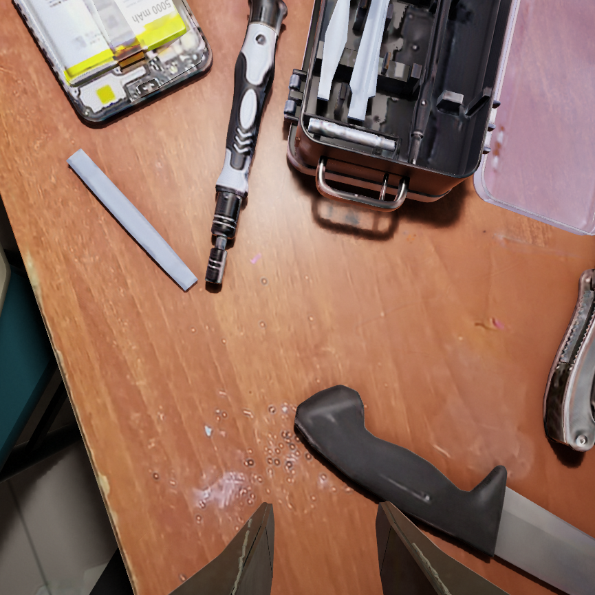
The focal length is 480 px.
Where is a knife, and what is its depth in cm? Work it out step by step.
Pixel: (494, 532)
Edges: (471, 546), (506, 476)
Span in pixels = √((506 − 471)² + (546 − 476)²) = 78 px
Actual span ≈ 4.3 cm
Distance = focal length × actual span ÷ span in pixels = 480 × 4.3 ÷ 78 = 26.5 cm
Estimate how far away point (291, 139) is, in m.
0.24
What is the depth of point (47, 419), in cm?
72.2
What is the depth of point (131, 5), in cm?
23.0
